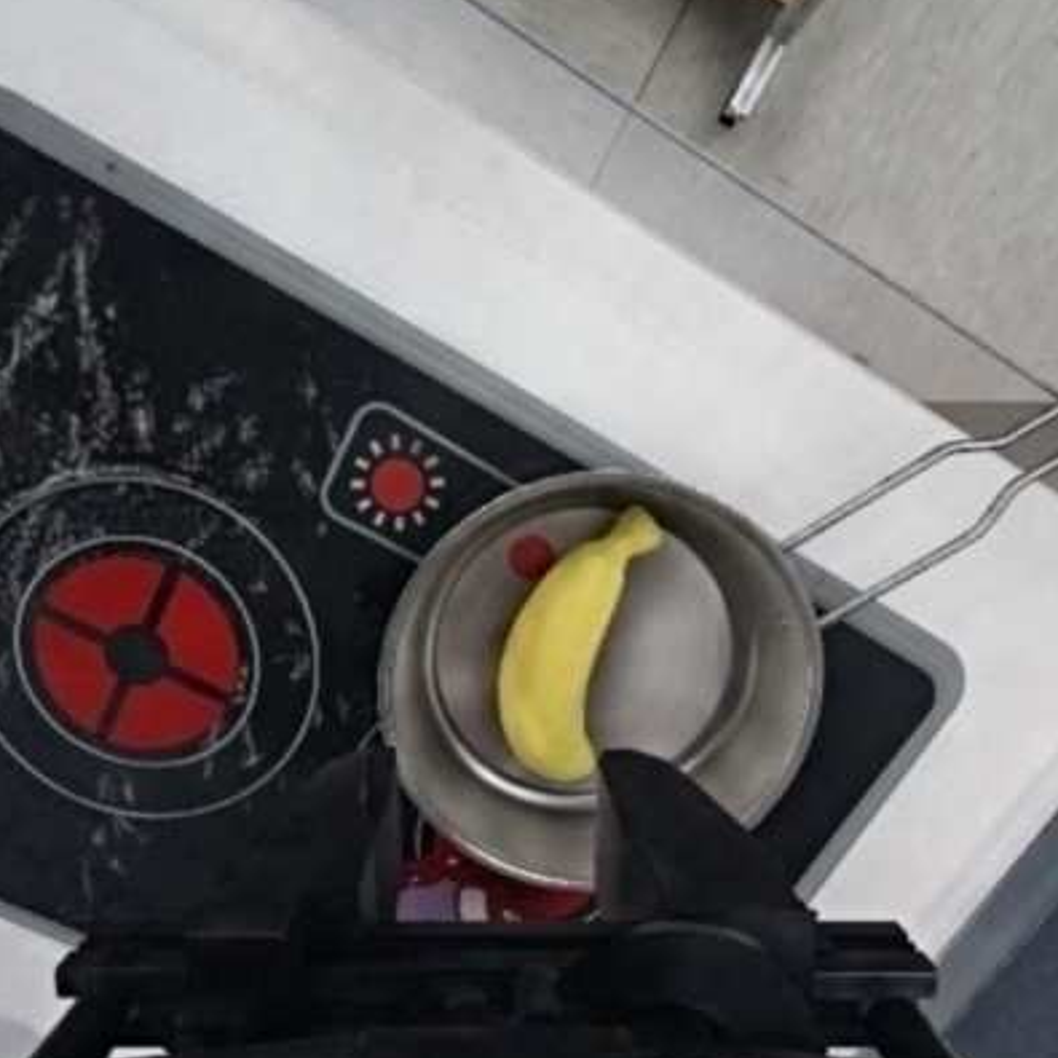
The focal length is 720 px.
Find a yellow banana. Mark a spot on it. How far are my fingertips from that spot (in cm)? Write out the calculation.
Where the fingertips would meet: pixel (497, 817), depth ~ 12.9 cm
Yellow banana: pixel (571, 628), depth ~ 16.4 cm
Forward = object depth - fingertip depth = 16.4 - 12.9 = 3.5 cm
Right of the fingertips ~ 1.7 cm
Down from the fingertips ~ -3.3 cm
Distance = sqrt(forward**2 + right**2 + down**2) = sqrt(3.5**2 + 1.7**2 + (-3.3)**2) = 5.1 cm
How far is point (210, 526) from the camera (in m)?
0.176
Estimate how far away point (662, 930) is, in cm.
7.0
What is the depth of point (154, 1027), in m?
0.083
